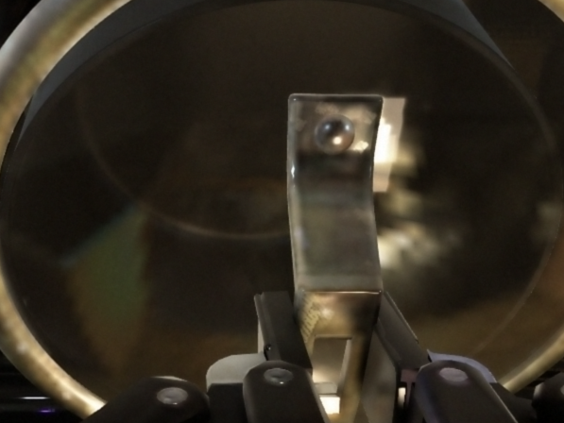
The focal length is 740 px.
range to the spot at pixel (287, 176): 15.9 centimetres
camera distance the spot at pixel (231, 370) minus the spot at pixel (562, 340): -8.0 centimetres
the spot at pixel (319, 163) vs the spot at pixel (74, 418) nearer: the spot at pixel (319, 163)
